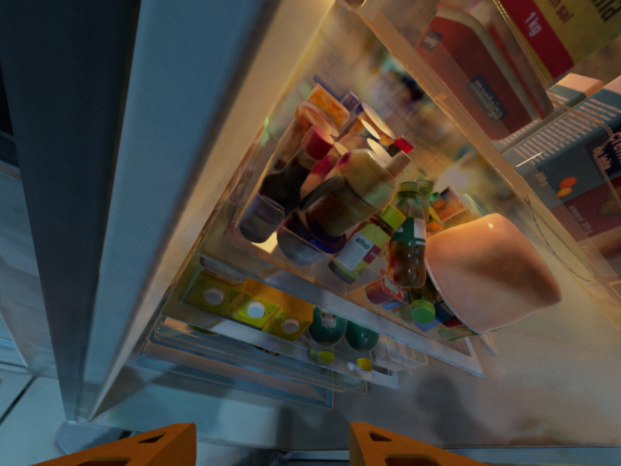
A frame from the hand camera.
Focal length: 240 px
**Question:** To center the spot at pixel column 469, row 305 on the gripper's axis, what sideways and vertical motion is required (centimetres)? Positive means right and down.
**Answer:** (+22.2, +3.9)

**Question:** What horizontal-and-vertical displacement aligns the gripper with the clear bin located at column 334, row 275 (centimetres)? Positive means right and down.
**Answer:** (+4.6, -0.1)

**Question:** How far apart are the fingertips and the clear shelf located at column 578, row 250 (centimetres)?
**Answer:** 33.7

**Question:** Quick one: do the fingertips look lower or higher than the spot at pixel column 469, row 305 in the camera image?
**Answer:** lower

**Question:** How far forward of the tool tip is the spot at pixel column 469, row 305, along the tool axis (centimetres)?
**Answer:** 23.7

